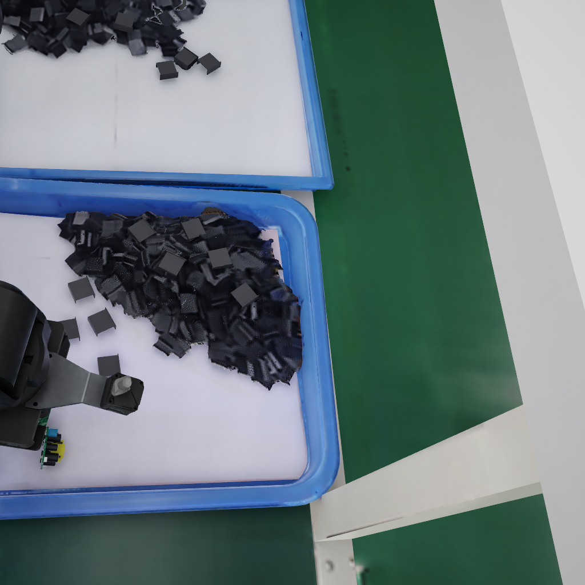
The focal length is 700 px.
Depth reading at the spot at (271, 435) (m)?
0.715 meters.
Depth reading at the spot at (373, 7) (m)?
1.016 meters.
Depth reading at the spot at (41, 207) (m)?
0.753 meters.
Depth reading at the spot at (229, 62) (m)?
0.900 meters.
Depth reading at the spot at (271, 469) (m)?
0.700 meters.
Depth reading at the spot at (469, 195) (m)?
0.915 meters.
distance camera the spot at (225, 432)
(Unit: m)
0.706 meters.
